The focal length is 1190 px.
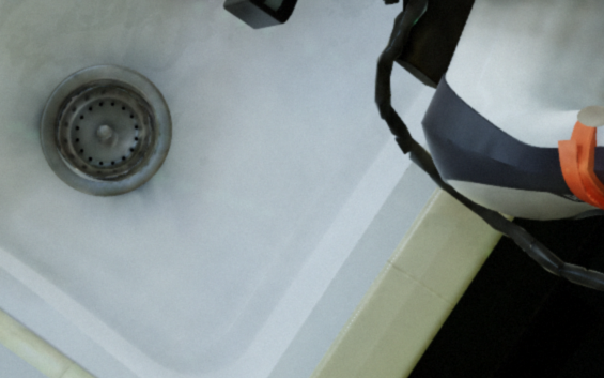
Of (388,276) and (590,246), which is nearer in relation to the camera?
(388,276)

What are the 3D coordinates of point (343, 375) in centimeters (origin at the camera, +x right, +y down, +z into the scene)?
(2.8, 12.5, 80.6)

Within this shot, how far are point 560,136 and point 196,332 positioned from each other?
54.0 centimetres

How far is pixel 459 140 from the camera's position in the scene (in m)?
0.563

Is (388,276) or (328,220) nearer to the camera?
(388,276)

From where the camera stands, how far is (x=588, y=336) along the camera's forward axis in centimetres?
173.1

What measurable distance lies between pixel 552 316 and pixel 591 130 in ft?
3.812

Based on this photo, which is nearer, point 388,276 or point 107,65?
point 388,276

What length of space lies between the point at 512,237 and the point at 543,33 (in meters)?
0.198

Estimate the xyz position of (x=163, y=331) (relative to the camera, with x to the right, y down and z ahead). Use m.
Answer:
(-0.115, 0.118, 0.991)

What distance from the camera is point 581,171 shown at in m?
0.489

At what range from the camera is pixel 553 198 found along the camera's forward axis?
548 mm

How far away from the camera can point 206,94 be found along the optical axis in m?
1.004

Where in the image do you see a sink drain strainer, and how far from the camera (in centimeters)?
(103,133), 100.6 centimeters

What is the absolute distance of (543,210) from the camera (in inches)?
22.43

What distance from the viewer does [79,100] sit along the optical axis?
101.4cm

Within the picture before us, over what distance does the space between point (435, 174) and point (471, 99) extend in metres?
0.164

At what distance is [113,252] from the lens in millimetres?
997
